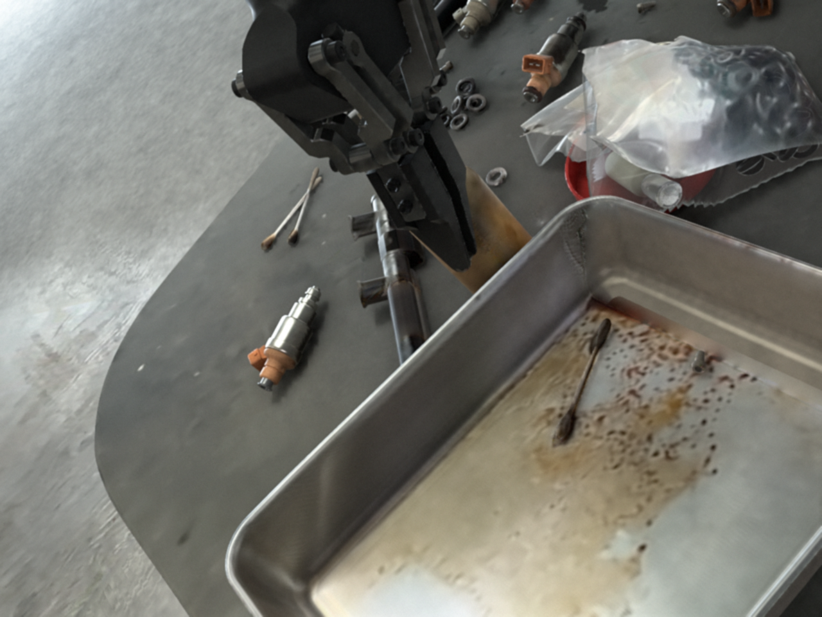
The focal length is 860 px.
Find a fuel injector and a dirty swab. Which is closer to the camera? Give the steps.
Fuel injector: pixel (291, 332), depth ~ 56.0 cm
Dirty swab: pixel (561, 427), depth ~ 41.1 cm
Comparison: 41.1 < 56.0
Closer: dirty swab
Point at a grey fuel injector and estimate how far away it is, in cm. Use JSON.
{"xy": [469, 17], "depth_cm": 65.6}
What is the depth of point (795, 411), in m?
0.370
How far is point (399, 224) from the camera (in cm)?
33.2
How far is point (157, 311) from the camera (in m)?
0.701
